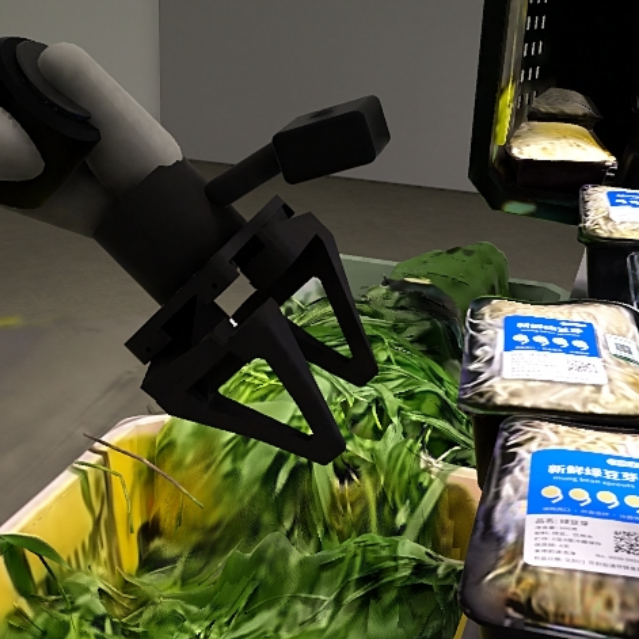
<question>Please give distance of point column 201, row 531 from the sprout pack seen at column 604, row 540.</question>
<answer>About 67.2 cm.</answer>
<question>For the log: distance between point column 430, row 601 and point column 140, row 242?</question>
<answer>About 53.8 cm, straight-line.</answer>
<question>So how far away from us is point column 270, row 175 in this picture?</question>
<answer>I'd estimate 46.1 cm.</answer>
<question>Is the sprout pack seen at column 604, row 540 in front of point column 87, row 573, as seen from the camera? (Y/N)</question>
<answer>Y</answer>
